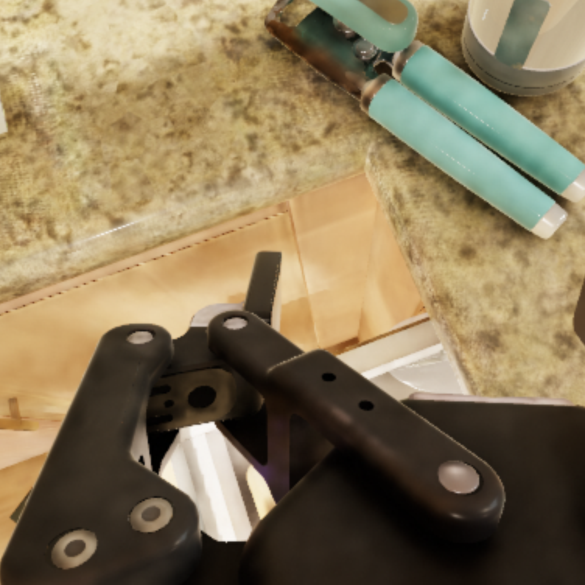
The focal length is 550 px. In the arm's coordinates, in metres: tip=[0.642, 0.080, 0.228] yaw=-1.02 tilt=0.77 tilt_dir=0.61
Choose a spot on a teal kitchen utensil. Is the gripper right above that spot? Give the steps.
Teal kitchen utensil: at (357, 38)
Where the gripper would land: (380, 360)
Error right in the picture ≈ -0.022 m
Error up in the picture ≈ 0.177 m
Picture right, in the arm's axes = (cos(yaw), sin(yaw)) = (cos(-1.02), sin(-1.02)) = (0.523, -0.852)
Picture up, in the arm's axes = (-sin(yaw), cos(yaw)) = (0.852, 0.523)
Move = error right × picture right + error up × picture up = -0.022 × (0.523, -0.852) + 0.177 × (0.852, 0.523) = (0.139, 0.111) m
Target = tip + move = (0.642, 0.080) + (0.139, 0.111) = (0.781, 0.191) m
Distance to move = √(0.139² + 0.111²) = 0.178 m
Lined up (within 0.02 m)? 0.178 ≥ 0.02, so no
